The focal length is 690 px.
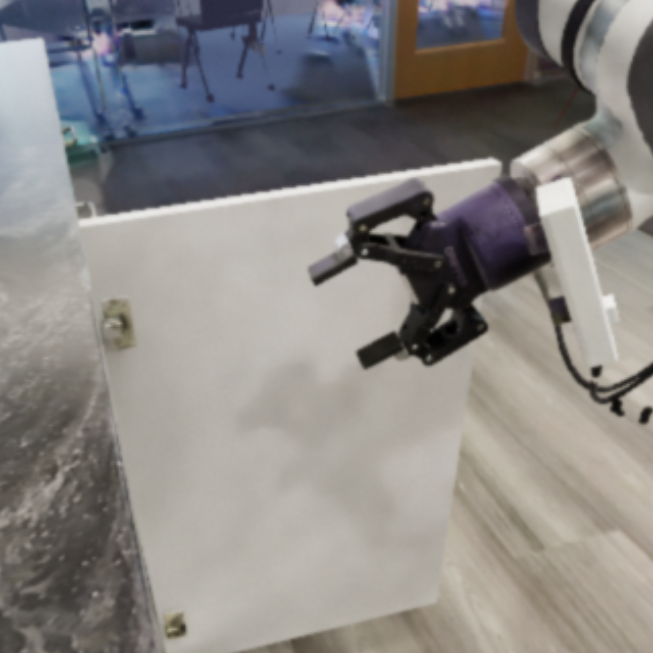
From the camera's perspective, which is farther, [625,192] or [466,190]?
[466,190]

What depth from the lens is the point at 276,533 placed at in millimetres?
919

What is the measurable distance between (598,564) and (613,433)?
16.24 inches

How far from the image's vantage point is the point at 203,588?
3.042 feet

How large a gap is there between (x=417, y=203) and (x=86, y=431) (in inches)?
12.04

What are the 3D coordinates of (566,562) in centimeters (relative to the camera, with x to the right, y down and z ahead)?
(44.2, 44.6, 131.8)

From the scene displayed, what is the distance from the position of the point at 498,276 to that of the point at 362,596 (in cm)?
69.3

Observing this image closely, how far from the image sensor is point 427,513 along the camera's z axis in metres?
0.995

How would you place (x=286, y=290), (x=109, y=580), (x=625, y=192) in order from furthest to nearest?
(x=286, y=290) → (x=625, y=192) → (x=109, y=580)

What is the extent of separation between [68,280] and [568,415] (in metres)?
1.499

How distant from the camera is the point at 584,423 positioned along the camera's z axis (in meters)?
1.681

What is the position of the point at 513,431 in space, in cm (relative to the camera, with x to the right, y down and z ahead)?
(42.6, 25.1, 165.3)

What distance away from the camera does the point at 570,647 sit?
1.159m

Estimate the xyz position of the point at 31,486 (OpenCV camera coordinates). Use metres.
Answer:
(-0.119, 0.065, 0.261)

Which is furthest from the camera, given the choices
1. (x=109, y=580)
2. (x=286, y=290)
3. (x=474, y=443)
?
(x=474, y=443)

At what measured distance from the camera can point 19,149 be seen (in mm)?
676

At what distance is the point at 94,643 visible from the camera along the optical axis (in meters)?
0.200

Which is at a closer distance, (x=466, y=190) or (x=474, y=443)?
(x=466, y=190)

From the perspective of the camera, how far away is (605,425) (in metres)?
1.674

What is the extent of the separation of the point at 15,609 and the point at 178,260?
0.501 metres

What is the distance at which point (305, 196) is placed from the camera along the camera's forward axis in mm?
697

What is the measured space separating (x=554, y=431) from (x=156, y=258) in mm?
1238
